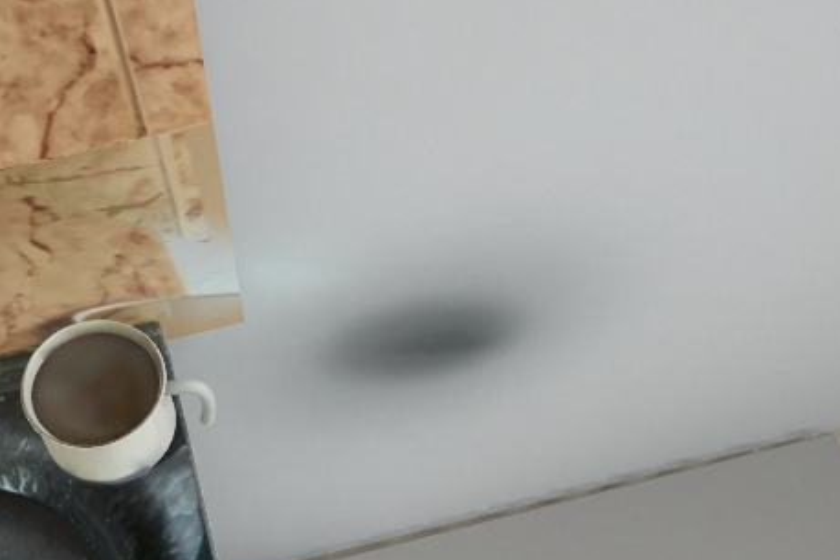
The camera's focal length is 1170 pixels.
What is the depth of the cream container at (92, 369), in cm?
116.3
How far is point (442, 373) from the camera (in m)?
1.515
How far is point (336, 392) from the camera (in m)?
1.490
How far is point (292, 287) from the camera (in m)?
1.238
